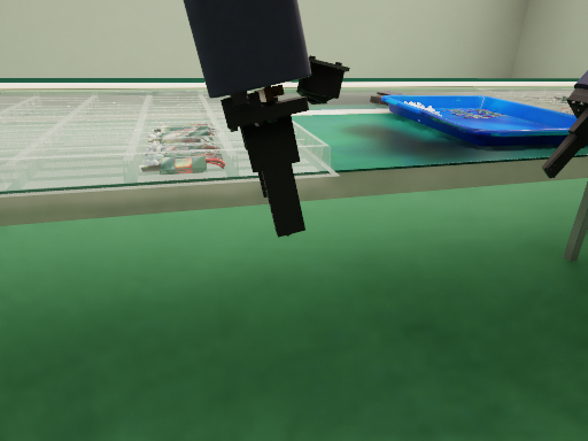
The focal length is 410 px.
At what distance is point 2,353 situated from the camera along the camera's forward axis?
4.037 feet

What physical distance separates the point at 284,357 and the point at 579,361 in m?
0.902

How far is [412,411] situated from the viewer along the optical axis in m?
1.071

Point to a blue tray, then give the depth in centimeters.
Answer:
(517, 131), 54.8 centimeters

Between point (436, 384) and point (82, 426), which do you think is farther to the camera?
point (436, 384)

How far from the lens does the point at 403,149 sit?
0.539 m

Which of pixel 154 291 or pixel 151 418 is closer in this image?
pixel 151 418

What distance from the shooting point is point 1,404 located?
1060mm

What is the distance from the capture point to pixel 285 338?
4.339 ft

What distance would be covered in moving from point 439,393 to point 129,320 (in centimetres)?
99.4

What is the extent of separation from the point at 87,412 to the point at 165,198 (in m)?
0.906

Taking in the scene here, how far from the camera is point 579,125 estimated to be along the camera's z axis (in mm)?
357

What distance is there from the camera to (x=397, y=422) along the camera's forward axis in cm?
104.1

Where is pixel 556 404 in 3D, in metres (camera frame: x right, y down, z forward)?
(0.703, 0.494, 1.103)

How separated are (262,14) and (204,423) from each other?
3.478ft

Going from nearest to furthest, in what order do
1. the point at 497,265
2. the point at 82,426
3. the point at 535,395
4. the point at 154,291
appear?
1. the point at 82,426
2. the point at 535,395
3. the point at 154,291
4. the point at 497,265

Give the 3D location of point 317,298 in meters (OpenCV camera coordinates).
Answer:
(0.088, 0.288, 1.533)

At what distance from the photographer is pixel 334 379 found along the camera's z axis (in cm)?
116.7
